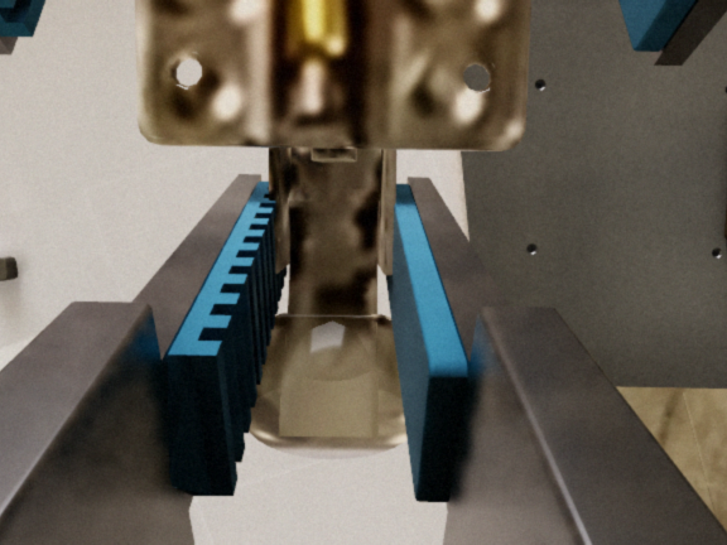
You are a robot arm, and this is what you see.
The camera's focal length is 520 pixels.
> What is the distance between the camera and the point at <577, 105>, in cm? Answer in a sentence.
The z-distance from the camera to the point at <577, 105> is 62.4 cm.
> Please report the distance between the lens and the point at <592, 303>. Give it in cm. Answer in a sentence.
The point at <592, 303> is at a depth of 64.5 cm.
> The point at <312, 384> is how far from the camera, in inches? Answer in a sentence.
The camera sees the point at <312, 384> at a depth of 3.1 in.
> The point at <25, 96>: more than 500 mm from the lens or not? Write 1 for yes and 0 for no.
0
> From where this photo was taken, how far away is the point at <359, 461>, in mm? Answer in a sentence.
The estimated depth of the point at <359, 461> from the camera is 224 mm.
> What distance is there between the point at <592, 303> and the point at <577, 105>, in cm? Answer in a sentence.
The 3D distance between the point at <592, 303> and the point at <577, 105> comes to 24.0 cm.
